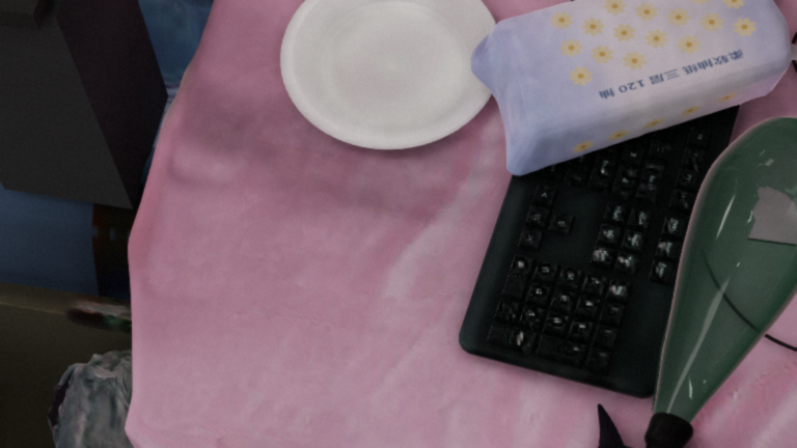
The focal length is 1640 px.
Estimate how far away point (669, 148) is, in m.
1.270
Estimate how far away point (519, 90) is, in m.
1.240
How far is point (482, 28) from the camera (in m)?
1.336
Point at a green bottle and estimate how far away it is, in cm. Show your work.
Location: (746, 291)
Edge pixels: (710, 399), (774, 117)
Span in the image = √((774 − 710)² + (399 − 117)²) = 289 px
Physical span ≈ 21.6 cm
Distance from the camera = focal length × physical span ÷ span in the image = 1640 × 21.6 ÷ 289 = 122.6 cm
